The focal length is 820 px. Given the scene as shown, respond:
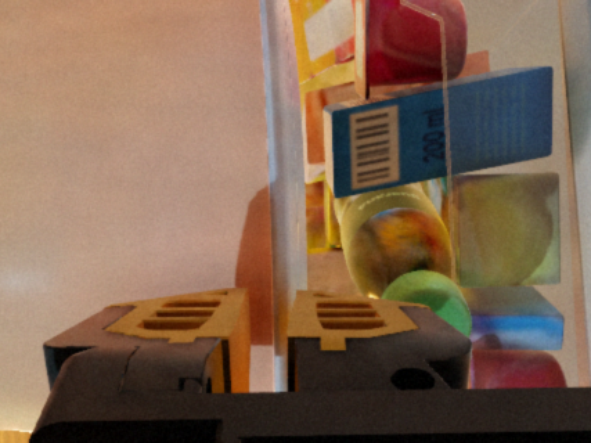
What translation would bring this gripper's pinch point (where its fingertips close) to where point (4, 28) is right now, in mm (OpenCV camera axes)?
(-63, -67, 7)

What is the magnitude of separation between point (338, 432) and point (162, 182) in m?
0.097

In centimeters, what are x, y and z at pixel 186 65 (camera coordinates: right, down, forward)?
(-2.4, -3.4, 18.0)

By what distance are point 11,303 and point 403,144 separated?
18.2cm

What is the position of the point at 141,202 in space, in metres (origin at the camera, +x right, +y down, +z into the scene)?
(-0.033, -0.004, 0.177)

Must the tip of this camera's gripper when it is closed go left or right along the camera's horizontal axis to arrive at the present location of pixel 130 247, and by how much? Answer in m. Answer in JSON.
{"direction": "left", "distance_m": 0.031}

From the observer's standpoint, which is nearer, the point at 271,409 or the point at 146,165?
the point at 271,409

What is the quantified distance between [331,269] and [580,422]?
0.346 m

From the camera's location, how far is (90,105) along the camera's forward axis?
17.9 cm

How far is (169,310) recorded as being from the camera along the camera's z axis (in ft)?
0.481

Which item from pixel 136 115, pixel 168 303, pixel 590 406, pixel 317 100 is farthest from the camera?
pixel 317 100

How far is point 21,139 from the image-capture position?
0.590ft

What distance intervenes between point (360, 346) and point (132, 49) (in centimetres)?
9.8

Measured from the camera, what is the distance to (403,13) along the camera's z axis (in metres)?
0.323

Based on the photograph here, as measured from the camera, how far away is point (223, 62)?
180 millimetres

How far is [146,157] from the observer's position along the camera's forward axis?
176mm

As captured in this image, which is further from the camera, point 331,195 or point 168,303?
point 331,195

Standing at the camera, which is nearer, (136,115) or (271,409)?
(271,409)

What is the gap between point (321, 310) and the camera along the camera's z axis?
0.146 meters

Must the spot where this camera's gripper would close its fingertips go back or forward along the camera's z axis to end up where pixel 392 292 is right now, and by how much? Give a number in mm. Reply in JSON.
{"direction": "forward", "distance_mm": 102}

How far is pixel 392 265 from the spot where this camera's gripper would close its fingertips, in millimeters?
132

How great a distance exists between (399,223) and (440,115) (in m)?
0.046

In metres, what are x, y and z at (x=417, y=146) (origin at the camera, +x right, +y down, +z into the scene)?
(0.048, -0.030, 0.324)

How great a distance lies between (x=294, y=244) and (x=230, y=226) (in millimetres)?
16

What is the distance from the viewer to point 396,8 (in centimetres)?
32.3

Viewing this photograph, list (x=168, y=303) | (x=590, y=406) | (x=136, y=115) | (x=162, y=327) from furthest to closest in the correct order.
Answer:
(x=136, y=115) → (x=168, y=303) → (x=162, y=327) → (x=590, y=406)

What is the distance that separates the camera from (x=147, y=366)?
0.341 ft
